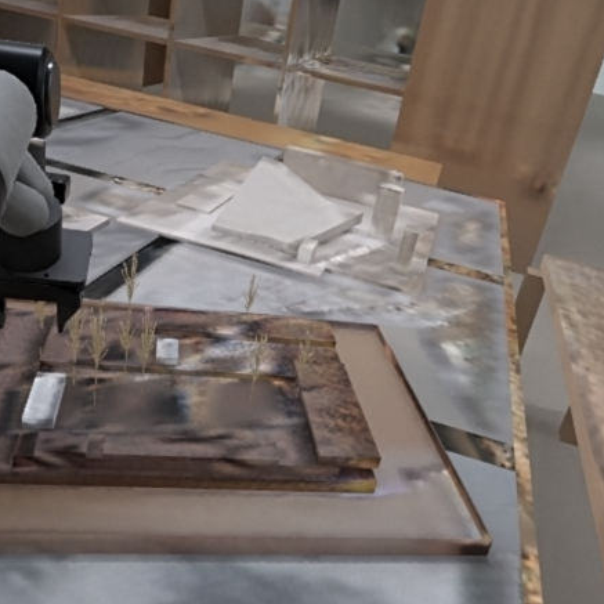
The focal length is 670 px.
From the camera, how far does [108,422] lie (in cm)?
68.3

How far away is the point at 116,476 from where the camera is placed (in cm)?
63.8

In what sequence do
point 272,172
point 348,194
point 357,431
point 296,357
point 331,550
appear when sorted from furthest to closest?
point 348,194, point 272,172, point 296,357, point 357,431, point 331,550

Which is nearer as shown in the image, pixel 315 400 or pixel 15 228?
pixel 15 228

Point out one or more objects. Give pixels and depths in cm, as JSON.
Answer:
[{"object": "brown site model", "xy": [259, 462], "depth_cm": 66.7}, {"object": "white model", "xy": [308, 235], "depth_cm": 128.6}]

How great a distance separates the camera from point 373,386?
890mm

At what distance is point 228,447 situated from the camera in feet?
2.209

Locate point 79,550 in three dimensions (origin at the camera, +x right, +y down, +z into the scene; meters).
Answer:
(-0.191, 0.214, 0.578)

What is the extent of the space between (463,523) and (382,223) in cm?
81.2

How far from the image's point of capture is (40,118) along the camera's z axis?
0.446m

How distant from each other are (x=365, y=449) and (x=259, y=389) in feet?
0.506

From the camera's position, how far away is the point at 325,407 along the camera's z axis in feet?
2.474

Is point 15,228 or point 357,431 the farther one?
point 357,431

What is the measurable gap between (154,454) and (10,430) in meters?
0.141

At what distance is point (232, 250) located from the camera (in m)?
1.218

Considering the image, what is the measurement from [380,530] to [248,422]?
17.7cm

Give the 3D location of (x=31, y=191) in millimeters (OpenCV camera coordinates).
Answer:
(-210, -86, 513)

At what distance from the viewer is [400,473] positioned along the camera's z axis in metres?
0.740
